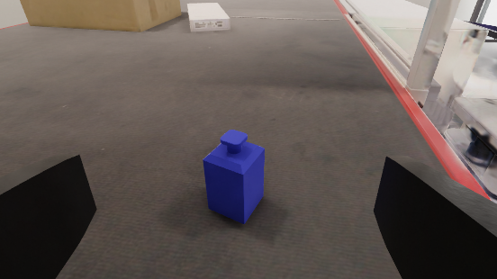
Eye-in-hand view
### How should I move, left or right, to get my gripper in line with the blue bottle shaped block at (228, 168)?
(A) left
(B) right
A

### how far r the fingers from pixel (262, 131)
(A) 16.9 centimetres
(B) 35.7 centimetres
B

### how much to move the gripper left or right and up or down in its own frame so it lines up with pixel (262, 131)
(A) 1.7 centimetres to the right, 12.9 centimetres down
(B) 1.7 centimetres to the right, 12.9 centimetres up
A

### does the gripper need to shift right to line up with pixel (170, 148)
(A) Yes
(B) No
B

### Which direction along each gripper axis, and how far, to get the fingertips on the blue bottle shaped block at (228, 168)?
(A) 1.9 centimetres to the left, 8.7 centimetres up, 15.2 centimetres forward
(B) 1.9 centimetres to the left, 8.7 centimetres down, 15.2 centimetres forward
B

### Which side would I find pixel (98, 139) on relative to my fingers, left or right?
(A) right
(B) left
B

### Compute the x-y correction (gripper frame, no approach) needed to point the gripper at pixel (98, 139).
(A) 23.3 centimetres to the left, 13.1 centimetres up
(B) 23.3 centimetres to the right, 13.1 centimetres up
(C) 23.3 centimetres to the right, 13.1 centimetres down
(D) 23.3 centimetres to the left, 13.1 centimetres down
D

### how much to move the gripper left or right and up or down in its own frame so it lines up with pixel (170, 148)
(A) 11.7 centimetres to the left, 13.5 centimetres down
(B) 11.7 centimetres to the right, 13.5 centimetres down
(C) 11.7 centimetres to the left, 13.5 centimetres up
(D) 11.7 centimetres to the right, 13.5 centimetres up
A

